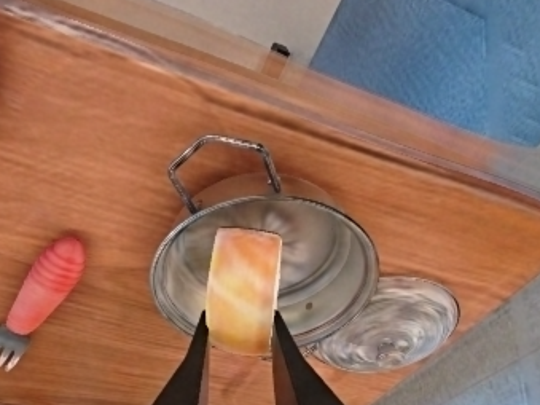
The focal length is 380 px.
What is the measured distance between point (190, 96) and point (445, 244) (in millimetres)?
148

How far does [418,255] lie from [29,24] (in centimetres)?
20.2

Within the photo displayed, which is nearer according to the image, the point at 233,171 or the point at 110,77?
the point at 110,77

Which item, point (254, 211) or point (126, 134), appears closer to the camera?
point (126, 134)

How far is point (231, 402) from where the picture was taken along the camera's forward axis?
0.286 m

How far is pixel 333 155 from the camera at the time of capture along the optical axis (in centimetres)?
16.6

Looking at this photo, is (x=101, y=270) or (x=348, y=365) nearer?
(x=101, y=270)

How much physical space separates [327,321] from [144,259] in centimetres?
9.8

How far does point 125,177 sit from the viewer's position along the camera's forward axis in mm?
160

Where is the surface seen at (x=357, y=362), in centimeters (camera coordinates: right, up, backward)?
(5.3, -10.0, -24.1)

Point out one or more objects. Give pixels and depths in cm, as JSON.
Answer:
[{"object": "utensil", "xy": [45, 290], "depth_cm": 17.6}]

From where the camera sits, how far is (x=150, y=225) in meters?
0.177

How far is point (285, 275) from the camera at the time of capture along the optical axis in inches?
8.09

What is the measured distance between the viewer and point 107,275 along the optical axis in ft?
0.637

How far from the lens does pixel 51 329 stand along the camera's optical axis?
217 millimetres

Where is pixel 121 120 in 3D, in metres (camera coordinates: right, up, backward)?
(-0.060, 0.033, -0.145)

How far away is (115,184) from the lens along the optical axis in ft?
0.530

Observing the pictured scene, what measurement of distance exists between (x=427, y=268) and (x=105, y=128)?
17.7 cm
